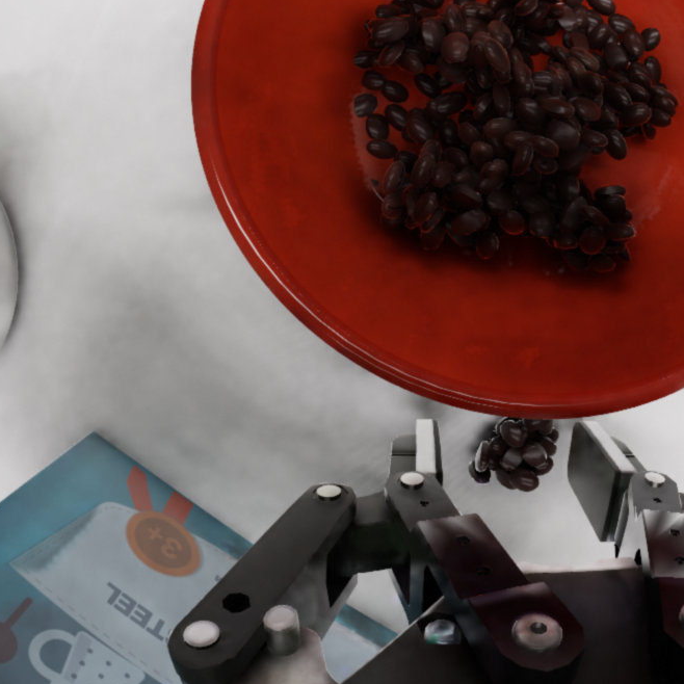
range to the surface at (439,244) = 0.155m.
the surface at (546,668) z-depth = 0.054m.
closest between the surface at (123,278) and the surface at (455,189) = The surface at (455,189).
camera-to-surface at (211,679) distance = 0.065m.
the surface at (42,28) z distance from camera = 0.169m.
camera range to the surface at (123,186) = 0.177m.
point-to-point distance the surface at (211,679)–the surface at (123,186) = 0.164m.
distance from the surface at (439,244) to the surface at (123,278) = 0.112m.
